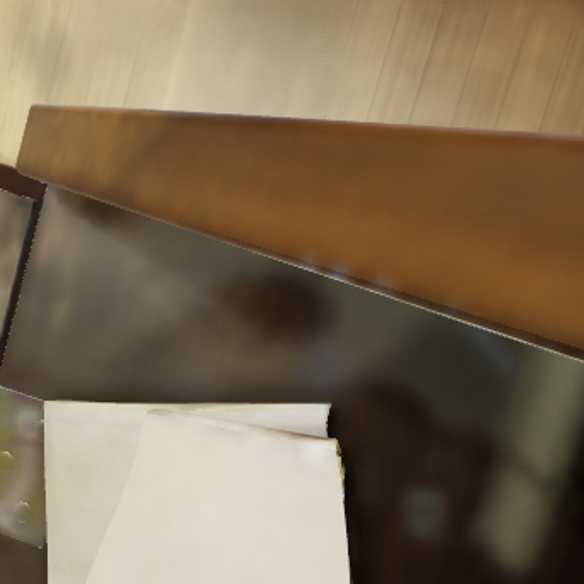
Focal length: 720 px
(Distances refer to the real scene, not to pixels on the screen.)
distance between point [218, 206] and point [63, 460]:
5.0 inches
distance between point [262, 284] and point [211, 476]:
2.2 inches
distance between point [272, 123] and point [34, 328]:
5.4 inches
point [63, 460] or point [218, 206] nearer camera:
Point [218, 206]
